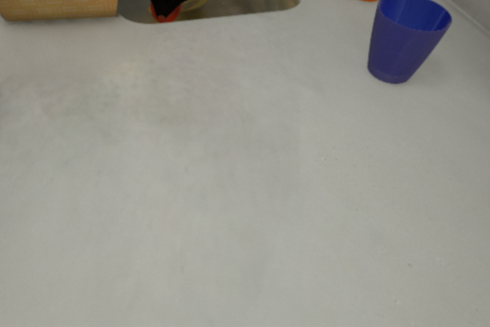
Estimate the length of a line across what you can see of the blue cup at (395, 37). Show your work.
Physical span ≈ 6.6 cm
Edge pixels: (372, 31), (434, 47)
Span in pixels = √((434 - 372)² + (47 - 31)²) = 64 px
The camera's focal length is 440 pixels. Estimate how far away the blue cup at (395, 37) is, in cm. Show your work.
Depth = focal length × physical span / span in pixels = 440 × 6.6 / 64 = 45.4 cm
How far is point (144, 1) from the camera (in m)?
0.892
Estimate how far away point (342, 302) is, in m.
0.329
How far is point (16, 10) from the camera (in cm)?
53.4
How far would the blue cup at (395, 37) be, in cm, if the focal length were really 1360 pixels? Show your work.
Depth = focal length × physical span / span in pixels = 1360 × 6.6 / 64 = 140.2 cm
